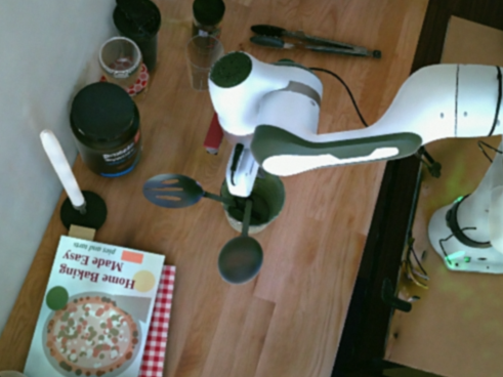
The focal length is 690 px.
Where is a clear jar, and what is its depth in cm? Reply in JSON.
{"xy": [119, 52], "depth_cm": 141.2}
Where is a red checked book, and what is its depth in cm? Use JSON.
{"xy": [163, 299], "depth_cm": 138.5}
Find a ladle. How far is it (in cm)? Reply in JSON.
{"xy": [243, 265], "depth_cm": 119.2}
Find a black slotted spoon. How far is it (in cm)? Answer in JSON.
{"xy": [195, 187], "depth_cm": 123.8}
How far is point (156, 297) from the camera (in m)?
1.384
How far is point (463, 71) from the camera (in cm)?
100.5
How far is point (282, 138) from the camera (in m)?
1.023
